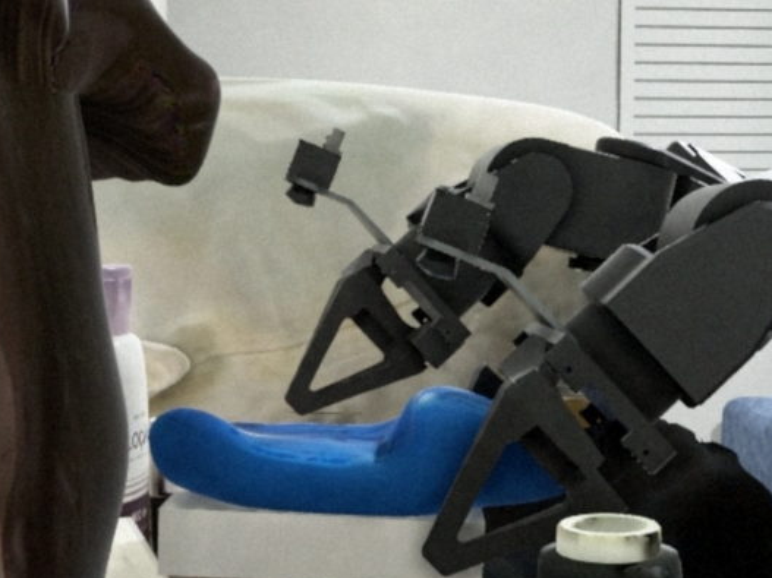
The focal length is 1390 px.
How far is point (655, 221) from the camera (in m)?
0.786
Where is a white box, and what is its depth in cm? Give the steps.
Pixel: (197, 520)
Edges: (158, 530), (423, 543)
Size in the image = √((423 − 158)² + (543 − 530)²) = 265 px
True size ≈ 10.6 cm
Distance = focal length × true size ÷ size in the image = 1390 × 10.6 ÷ 265 = 55.6 cm
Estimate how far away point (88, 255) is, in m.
0.462
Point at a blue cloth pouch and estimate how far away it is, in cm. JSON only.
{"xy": [437, 439], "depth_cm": 55.3}
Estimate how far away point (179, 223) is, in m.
0.932
